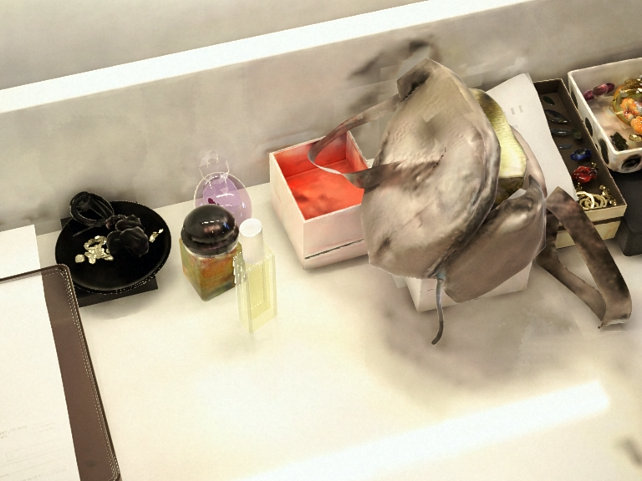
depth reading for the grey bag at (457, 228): 0.850 m.
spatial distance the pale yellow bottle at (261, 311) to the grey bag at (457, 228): 0.187 m.
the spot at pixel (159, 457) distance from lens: 0.886 m.
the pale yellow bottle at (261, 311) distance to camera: 0.942 m.
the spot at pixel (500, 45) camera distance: 1.011 m.
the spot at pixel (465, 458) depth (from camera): 0.879 m.
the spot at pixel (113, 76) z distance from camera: 0.932 m.
